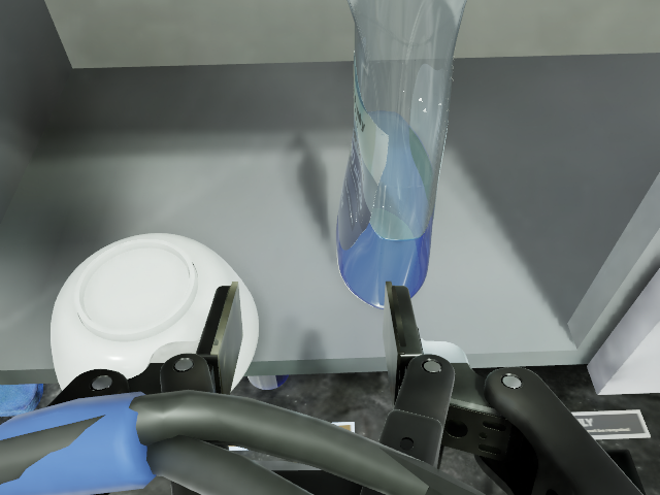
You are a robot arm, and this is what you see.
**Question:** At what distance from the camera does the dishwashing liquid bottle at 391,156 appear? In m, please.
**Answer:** The dishwashing liquid bottle at 391,156 sits about 0.238 m away.

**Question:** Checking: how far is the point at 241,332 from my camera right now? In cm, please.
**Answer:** It's roughly 18.7 cm from the lens.

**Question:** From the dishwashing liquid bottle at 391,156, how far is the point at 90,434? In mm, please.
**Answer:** About 191 mm, straight-line.

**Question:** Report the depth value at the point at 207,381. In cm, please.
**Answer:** The camera is 13.5 cm from the point at 207,381.

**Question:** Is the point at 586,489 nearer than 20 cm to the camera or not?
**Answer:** Yes.

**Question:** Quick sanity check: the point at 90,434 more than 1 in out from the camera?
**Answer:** Yes.

